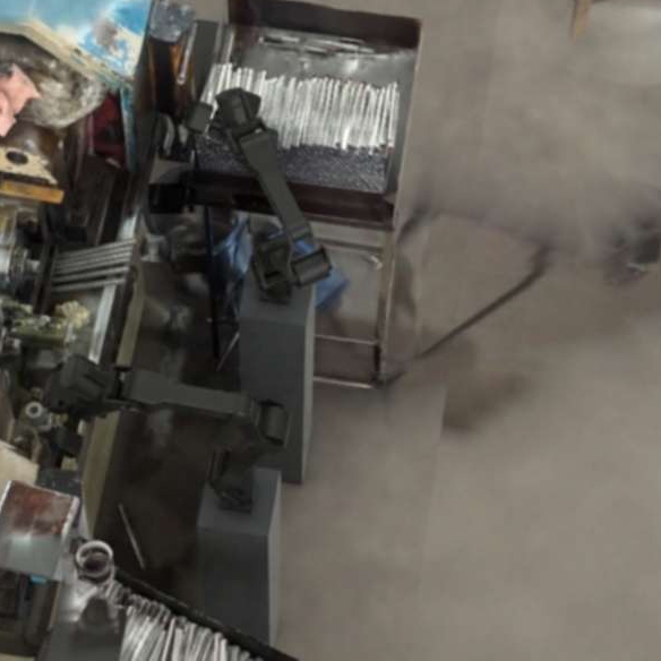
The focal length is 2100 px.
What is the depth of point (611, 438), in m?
5.100
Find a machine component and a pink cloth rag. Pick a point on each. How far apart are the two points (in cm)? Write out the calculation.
Machine component: pixel (6, 260), depth ≈ 405.4 cm
Pink cloth rag: pixel (1, 99), depth ≈ 402.3 cm
Offset across the image ≈ 31.0 cm
Depth offset = 405.4 − 402.3 = 3.1 cm
Total distance = √(offset across the image² + depth offset²) = √(31.0² + 3.1²) = 31.2 cm
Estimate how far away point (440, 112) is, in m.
5.549
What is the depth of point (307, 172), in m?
4.339
